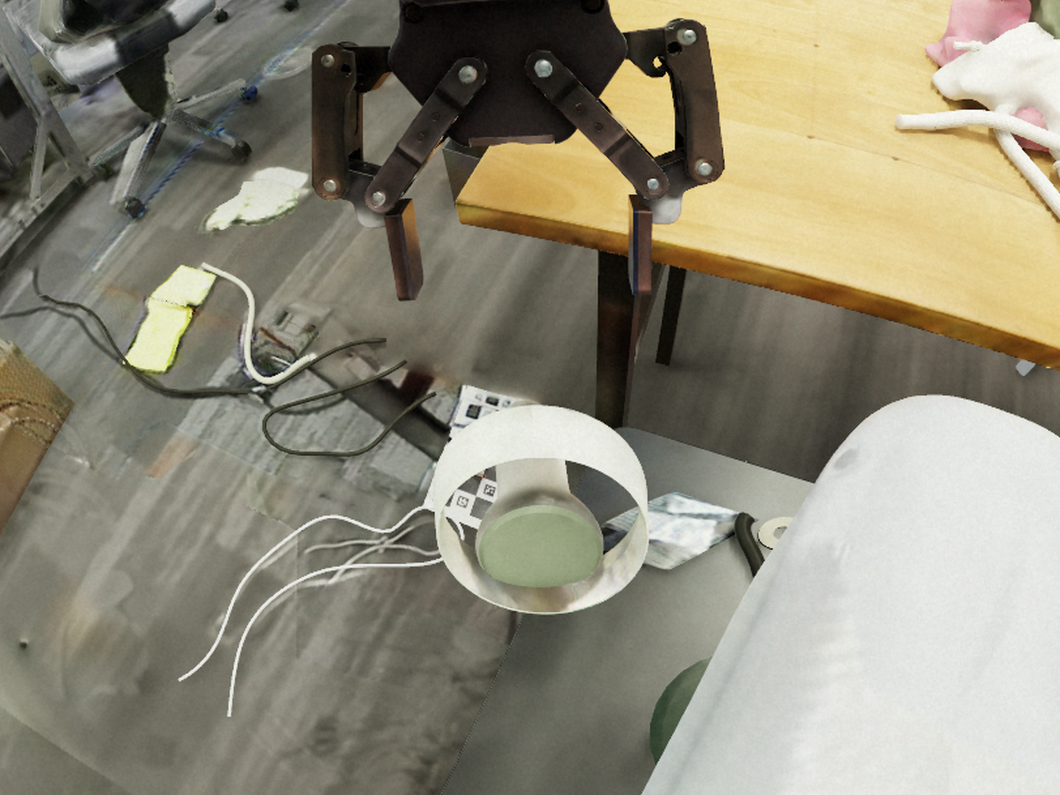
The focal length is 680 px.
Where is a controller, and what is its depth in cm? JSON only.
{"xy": [563, 558], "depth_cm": 26.5}
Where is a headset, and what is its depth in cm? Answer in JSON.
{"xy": [896, 594], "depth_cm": 10.9}
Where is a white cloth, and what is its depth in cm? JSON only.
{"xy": [1041, 65], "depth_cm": 39.4}
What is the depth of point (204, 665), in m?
1.15
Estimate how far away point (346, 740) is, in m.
1.05
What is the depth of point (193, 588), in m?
1.24
